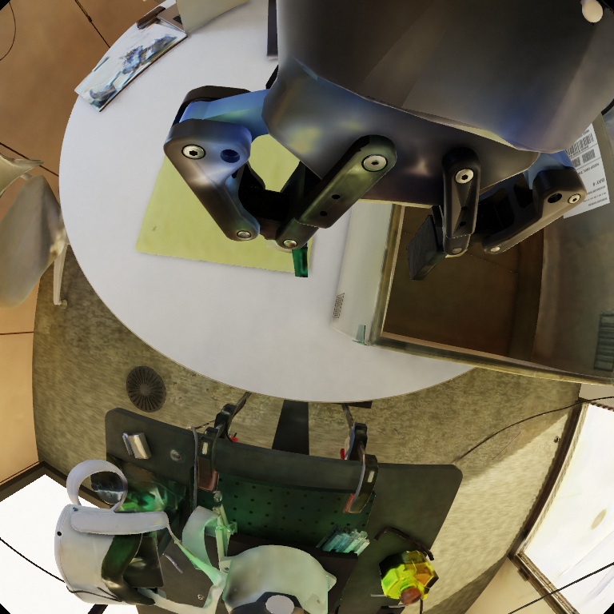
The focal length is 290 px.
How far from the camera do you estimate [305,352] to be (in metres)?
0.471

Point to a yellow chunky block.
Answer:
[410,570]

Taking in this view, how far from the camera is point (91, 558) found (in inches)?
6.89

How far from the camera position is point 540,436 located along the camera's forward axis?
1.186 meters

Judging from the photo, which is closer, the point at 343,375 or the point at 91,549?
the point at 91,549

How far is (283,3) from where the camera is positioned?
1.23 inches

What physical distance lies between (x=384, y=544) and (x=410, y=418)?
86.9 cm

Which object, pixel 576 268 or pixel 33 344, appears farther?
pixel 33 344

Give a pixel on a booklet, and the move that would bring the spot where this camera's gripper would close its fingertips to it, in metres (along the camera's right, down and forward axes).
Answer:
(144, 38), offset (-0.476, -0.713, 0.308)

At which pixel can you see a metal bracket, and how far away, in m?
[139, 444], 0.371 m

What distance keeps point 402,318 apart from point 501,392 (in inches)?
45.56

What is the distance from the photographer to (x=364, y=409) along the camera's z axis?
1185 mm

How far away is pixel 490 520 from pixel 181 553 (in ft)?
5.725

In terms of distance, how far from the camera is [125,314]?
1.545ft

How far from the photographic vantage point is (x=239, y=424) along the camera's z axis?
1.181 meters

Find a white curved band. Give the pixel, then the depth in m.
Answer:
(105, 480), 0.301 m

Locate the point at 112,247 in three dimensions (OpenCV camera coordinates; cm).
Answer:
(-37.5, -11.5, 47.3)

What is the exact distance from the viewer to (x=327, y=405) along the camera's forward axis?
3.886 ft

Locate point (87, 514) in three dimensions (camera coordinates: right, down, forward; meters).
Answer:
(-0.251, 0.237, 0.209)

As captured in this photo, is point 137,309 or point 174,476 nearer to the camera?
point 174,476

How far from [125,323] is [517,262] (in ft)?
2.481
